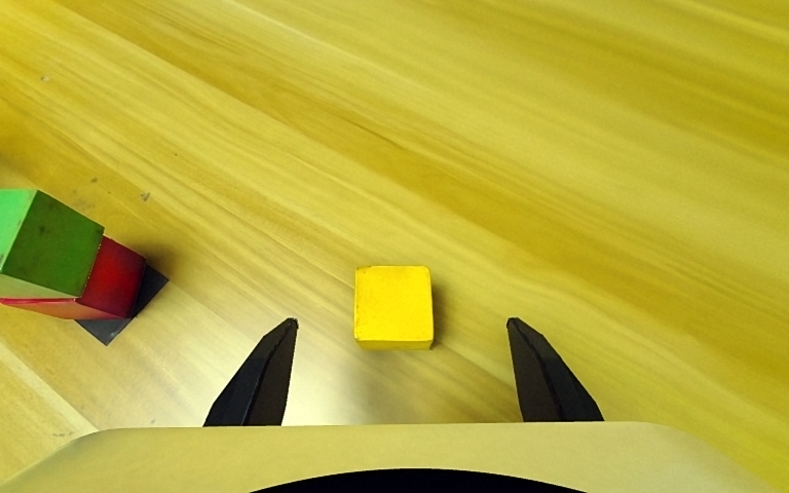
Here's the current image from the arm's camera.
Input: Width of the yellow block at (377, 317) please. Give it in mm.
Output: Approximately 38 millimeters.
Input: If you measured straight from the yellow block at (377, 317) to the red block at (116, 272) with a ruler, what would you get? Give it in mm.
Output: Approximately 155 millimeters.
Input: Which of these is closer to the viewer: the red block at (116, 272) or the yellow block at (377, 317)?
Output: The yellow block.
